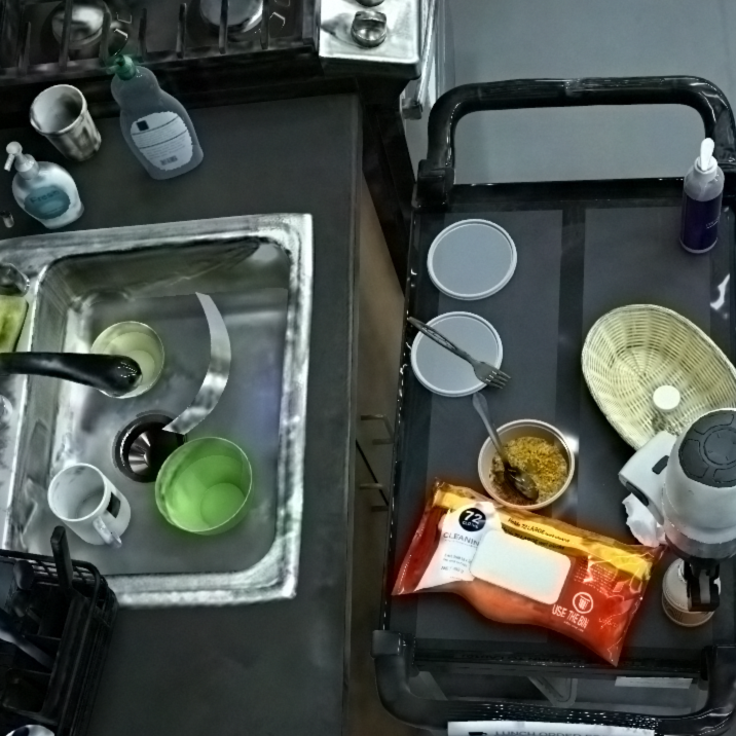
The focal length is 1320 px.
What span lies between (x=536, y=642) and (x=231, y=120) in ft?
2.84

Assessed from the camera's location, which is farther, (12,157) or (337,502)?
(12,157)

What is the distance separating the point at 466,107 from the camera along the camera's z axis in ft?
5.83

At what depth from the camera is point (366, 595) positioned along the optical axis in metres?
1.87

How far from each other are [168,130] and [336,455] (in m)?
0.51

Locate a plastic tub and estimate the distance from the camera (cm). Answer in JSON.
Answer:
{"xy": [562, 446], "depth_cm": 163.5}

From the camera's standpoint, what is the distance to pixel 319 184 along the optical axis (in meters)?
1.85

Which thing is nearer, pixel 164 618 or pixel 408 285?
pixel 164 618

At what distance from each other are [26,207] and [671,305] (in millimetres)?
880

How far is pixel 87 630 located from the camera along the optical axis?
150.4 cm

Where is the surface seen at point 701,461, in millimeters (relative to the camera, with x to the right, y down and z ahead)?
(278, 78, 1107)

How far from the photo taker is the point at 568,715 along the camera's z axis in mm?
1409

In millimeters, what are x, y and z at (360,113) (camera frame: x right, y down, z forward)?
(-11, -359, 1911)

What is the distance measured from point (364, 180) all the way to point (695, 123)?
100.4cm

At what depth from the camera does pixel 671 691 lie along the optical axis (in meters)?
1.83

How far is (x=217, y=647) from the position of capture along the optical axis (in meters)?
1.59

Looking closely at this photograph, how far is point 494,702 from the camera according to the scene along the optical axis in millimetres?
1429
